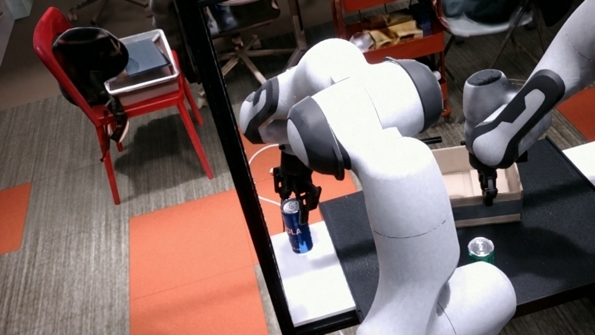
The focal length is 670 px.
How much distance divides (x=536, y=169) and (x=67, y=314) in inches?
72.38

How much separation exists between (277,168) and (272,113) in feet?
1.255

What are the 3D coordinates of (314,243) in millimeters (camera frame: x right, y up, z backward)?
(43, -189, -1667)

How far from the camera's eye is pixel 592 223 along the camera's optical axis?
1542 millimetres

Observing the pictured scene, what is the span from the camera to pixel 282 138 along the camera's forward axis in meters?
1.268

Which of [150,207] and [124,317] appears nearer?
[124,317]

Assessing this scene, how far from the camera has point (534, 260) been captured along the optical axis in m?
1.490

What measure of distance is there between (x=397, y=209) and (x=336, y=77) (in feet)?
0.702

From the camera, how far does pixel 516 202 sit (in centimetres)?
155.0

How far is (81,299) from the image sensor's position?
2.652 metres

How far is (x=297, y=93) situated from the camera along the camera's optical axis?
3.338 ft

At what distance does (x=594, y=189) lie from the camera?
5.315ft

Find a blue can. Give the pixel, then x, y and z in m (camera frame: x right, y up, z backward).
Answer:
(305,242), at (0.018, -0.169, -1.510)

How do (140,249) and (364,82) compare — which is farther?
(140,249)

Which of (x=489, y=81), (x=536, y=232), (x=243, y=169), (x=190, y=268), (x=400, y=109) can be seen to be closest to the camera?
(x=400, y=109)

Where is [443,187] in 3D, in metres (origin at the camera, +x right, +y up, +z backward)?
(0.188, -0.026, -0.859)

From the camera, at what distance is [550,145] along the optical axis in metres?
1.780

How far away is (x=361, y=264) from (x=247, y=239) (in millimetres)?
1222
